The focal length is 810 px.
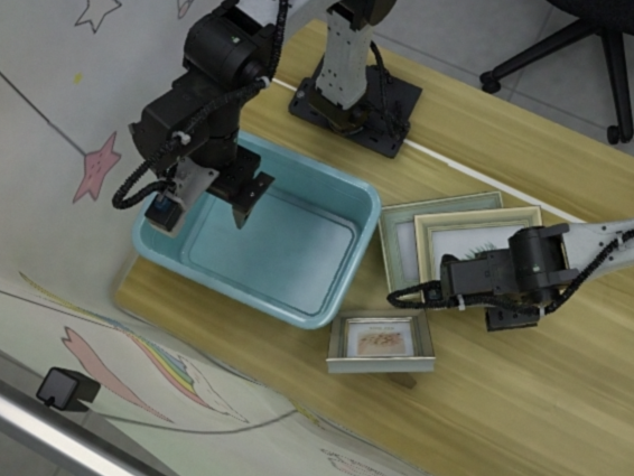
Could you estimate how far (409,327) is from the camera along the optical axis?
48.23 inches

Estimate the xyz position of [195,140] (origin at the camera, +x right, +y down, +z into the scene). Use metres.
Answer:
(-0.126, -0.101, 0.844)

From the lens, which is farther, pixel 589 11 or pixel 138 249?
pixel 589 11

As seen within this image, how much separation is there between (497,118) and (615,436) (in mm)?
529

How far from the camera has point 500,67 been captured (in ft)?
6.71

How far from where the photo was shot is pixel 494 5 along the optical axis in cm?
219.2

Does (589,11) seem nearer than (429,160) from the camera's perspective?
No

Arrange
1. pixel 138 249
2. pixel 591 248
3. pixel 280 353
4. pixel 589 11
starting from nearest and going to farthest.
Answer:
1. pixel 591 248
2. pixel 138 249
3. pixel 280 353
4. pixel 589 11

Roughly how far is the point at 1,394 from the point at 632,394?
43.56 inches

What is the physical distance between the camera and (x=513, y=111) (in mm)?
1340

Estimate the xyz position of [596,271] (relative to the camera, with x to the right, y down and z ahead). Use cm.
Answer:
(30.3, 3.6, 87.9)

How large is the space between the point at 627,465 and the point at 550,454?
4.40 inches

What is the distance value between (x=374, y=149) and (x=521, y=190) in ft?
0.81

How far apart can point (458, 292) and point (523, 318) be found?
0.16 meters

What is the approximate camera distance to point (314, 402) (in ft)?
4.12

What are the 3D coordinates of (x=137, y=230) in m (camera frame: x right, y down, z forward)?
(-0.256, -0.011, 1.161)

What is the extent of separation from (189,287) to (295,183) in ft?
0.80

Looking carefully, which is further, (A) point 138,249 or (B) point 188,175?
(A) point 138,249

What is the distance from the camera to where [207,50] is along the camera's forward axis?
80.8cm

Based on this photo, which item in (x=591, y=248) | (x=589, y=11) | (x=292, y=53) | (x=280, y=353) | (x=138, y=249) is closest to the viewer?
(x=591, y=248)

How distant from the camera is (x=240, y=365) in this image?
1278mm

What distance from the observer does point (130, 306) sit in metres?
1.31

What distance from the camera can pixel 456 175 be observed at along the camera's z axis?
1.32 meters
